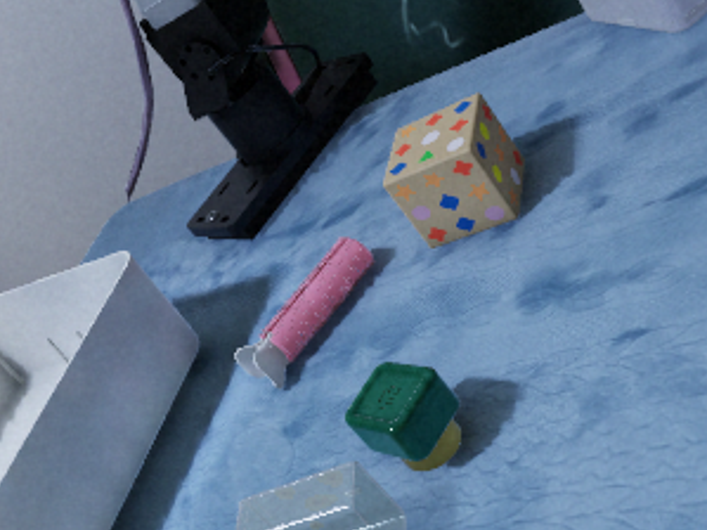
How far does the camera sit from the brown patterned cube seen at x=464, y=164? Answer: Somewhere near 56 cm.
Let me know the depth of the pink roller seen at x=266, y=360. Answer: The depth is 58 cm.
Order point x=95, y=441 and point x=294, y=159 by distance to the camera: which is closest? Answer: Point x=95, y=441 sits closer.
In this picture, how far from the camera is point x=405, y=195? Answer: 58 cm, roughly.
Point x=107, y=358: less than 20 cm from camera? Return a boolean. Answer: False
